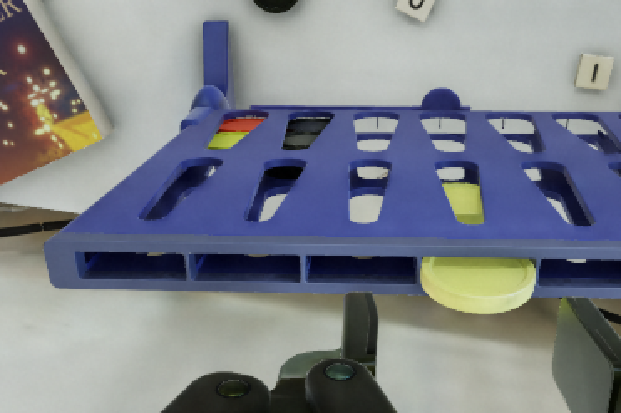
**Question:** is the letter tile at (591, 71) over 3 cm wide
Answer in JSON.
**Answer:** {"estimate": false}

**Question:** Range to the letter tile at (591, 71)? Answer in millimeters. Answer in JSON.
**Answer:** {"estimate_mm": 412}

